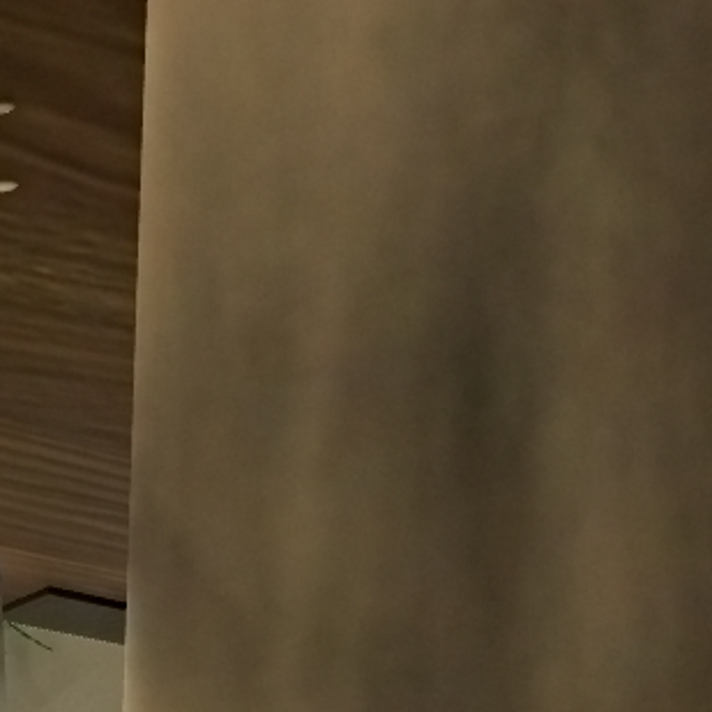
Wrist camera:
the mug at <673, 369> depth estimate: 14.6 cm.
distance pixel <224, 337> to pixel <222, 56>: 2.7 cm.
distance from camera to pixel <72, 146>: 26.1 cm.
